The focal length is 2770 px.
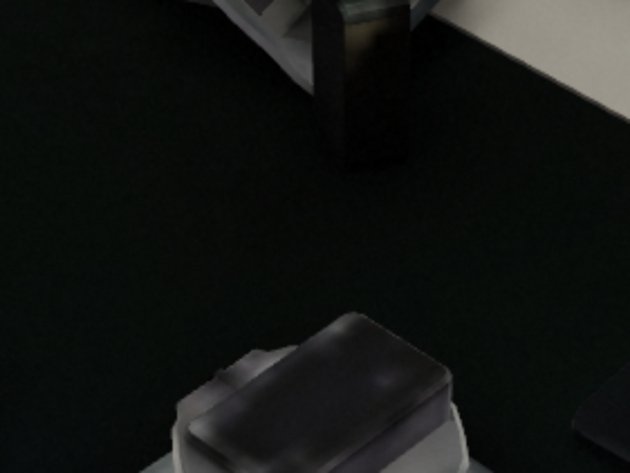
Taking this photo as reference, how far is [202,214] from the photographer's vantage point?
0.491m

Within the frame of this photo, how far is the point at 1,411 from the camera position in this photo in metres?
0.453

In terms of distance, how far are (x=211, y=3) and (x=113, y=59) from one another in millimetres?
23

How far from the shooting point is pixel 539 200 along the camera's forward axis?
1.616 ft

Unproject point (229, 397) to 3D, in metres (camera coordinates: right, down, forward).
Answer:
(-0.013, 0.024, 0.416)

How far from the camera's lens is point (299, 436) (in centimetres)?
41.0

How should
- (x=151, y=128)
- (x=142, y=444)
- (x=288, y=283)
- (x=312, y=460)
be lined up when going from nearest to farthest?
(x=312, y=460) → (x=142, y=444) → (x=288, y=283) → (x=151, y=128)

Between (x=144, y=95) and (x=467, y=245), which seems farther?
(x=144, y=95)

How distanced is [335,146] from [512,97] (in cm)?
3.7

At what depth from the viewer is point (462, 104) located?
0.514m

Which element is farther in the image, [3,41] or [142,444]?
[3,41]

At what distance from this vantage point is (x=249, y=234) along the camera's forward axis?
1.596 ft

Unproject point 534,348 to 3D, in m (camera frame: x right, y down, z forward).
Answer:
(0.037, 0.019, 0.463)

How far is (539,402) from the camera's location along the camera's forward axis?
1.486 feet

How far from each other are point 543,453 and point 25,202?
0.358 feet

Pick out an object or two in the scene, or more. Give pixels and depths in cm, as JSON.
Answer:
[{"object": "black rectangular block", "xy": [341, 75], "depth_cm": 48.6}]

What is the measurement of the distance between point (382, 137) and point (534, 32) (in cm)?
5.0

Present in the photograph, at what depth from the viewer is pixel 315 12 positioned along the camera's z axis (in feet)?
1.622
